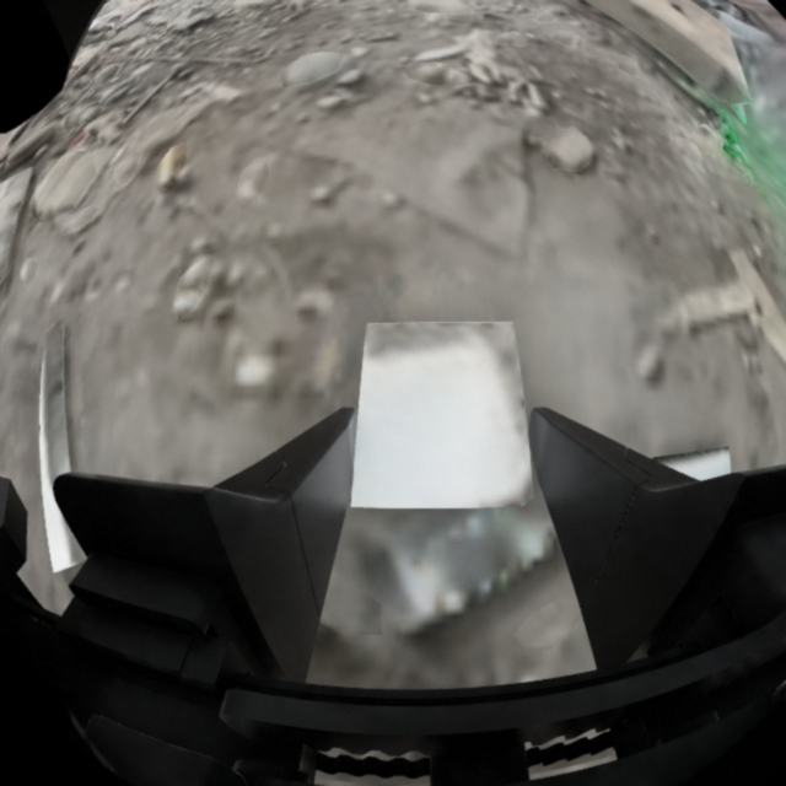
The white rectangular slab near (x=448, y=394) measures 48 mm across.
